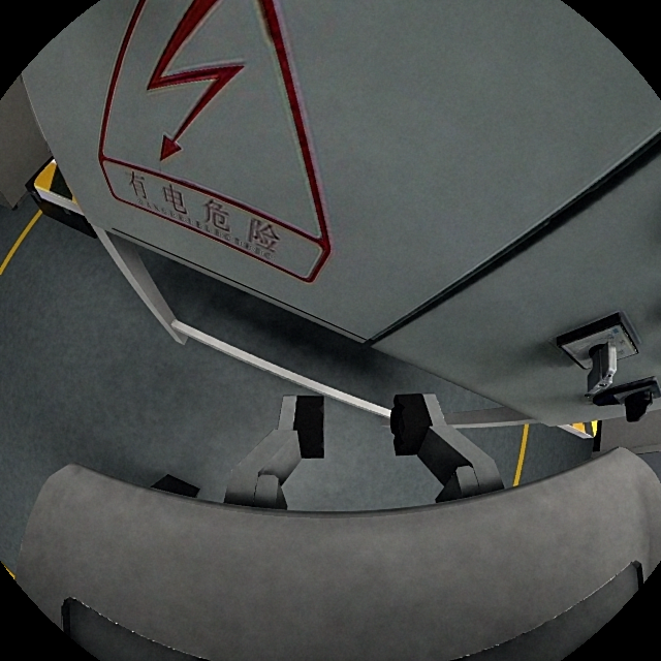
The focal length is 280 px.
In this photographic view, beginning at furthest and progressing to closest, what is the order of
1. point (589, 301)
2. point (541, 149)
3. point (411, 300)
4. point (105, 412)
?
point (105, 412) → point (411, 300) → point (589, 301) → point (541, 149)

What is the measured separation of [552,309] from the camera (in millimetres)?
119

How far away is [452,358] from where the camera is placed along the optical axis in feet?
0.706

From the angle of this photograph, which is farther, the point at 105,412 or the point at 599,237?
the point at 105,412

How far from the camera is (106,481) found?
0.164 ft

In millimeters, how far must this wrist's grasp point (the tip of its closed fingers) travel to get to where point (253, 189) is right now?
110

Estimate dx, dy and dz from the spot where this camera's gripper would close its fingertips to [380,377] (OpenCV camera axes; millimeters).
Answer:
(218, 186, 1137)

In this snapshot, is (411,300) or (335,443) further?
(335,443)

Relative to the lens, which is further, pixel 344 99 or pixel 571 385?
pixel 571 385

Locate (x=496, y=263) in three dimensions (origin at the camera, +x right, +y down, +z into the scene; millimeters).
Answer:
(80, -32, 115)

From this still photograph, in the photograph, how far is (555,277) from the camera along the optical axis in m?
0.100

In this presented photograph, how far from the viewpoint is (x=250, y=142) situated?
0.309 ft

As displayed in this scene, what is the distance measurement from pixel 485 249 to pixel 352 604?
13.1cm

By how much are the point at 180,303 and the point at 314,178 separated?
1156mm

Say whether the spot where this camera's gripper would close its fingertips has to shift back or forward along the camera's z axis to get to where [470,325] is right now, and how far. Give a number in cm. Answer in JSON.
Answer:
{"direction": "forward", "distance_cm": 6.1}

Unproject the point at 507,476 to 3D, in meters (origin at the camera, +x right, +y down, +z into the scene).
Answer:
(1.084, 0.895, 1.293)

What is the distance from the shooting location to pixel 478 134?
64 millimetres

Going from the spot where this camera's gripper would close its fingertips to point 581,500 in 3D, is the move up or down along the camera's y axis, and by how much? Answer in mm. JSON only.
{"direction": "down", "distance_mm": 17}

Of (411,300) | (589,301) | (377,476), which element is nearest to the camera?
(589,301)

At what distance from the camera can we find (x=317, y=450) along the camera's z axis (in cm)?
8.9

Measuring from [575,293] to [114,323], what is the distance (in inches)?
53.37

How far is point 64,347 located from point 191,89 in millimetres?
1373

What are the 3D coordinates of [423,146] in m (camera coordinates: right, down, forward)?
(0.032, -0.063, 0.077)

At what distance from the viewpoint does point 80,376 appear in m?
0.831

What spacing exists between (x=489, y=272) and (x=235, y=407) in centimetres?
105.9

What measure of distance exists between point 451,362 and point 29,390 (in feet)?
5.182

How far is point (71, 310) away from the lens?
34.82 inches
